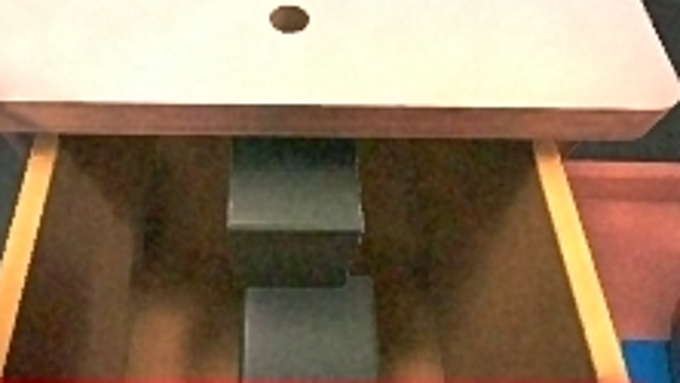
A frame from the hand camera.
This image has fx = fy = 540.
Are the camera and the spot at 347,289 separated by more than 7 centimeters? (Y/N)
Y
Figure out the depth difference between the spot at 580,176 and the closer spot at 142,271
Use centimetres. Just the number.
4.8
distance from camera to the spot at 473,314 (centimetres)? Just the number.
15.3
quick q: the spot at 148,271 farther from cam than the spot at 350,286? (Y/N)
Y
depth from camera for the spot at 71,320
Use centimetres. Just the number.
11.5
Tell me how far it is between the spot at 148,271 and the spot at 347,289. Use centimetres. Just the number.
7.6
What is the direct line distance between the spot at 142,271 and the spot at 350,286 (centimetres)? Just the number.
7.8
